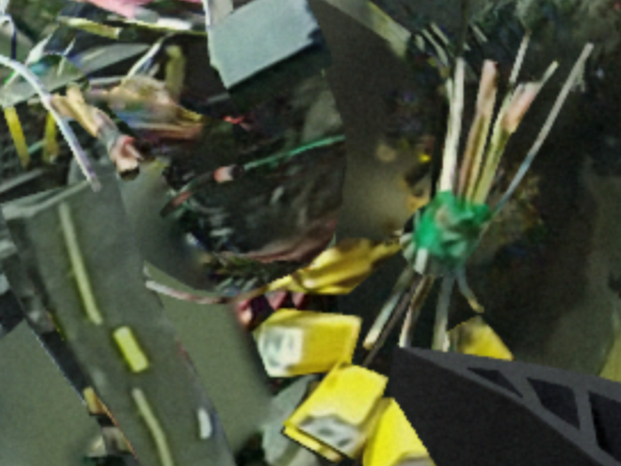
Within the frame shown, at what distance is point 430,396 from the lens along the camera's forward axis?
0.360 ft

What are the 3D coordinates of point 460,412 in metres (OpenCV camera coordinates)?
(0.025, 0.029, 0.100)

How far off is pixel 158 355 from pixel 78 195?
71 millimetres

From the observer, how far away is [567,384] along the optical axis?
9.1cm

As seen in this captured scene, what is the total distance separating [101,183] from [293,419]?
0.399 ft

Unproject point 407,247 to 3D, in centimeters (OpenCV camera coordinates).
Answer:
(4.0, 0.6, 25.9)

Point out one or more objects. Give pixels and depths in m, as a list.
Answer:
- flat grey-green rectangular slab [44,238]: 0.228 m

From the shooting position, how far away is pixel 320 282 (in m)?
0.301

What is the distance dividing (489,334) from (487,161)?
0.115 m

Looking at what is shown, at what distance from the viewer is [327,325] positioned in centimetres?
26.6

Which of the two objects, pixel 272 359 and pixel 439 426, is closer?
pixel 439 426

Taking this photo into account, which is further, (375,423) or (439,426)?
(375,423)

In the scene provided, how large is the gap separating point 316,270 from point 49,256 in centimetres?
12.8

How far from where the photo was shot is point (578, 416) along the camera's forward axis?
3.21 inches

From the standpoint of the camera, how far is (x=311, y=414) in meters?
0.244

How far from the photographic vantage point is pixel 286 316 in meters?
0.264

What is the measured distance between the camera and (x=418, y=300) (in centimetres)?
26.4
